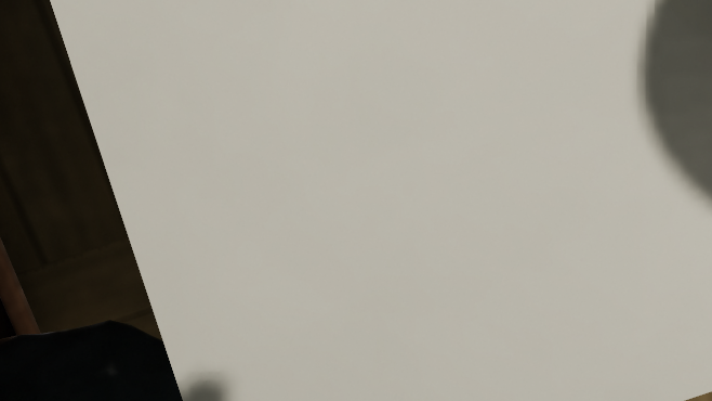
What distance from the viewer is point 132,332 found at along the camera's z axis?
44.4 cm

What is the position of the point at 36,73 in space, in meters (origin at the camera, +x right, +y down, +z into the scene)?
(-0.195, -0.078, 0.595)

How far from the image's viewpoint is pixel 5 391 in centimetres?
42.5

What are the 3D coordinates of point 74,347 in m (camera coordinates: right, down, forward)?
(-0.125, 0.065, 0.434)

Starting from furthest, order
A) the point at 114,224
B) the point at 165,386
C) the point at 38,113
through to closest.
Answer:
the point at 114,224 > the point at 38,113 > the point at 165,386

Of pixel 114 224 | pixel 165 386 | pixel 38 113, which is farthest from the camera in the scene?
pixel 114 224

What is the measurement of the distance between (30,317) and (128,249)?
3.01 inches

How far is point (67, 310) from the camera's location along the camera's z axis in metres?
0.666

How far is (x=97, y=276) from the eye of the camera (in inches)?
26.05

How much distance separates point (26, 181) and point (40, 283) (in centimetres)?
7.4

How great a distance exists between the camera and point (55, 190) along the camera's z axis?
62.9cm

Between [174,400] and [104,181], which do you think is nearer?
[174,400]

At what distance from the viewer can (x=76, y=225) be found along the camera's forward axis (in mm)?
642

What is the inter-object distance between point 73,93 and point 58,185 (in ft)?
0.206

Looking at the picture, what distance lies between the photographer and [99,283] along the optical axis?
26.13 inches

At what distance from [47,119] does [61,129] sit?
0.035 ft

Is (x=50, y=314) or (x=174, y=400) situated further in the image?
(x=50, y=314)

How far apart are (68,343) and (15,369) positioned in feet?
0.081

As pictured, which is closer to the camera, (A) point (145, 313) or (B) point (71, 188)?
(B) point (71, 188)

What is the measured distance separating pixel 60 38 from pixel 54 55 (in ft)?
0.037

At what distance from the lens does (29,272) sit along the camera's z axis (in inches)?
25.49

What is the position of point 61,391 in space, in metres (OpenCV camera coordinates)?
(-0.128, 0.083, 0.426)

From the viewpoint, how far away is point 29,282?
2.133 feet
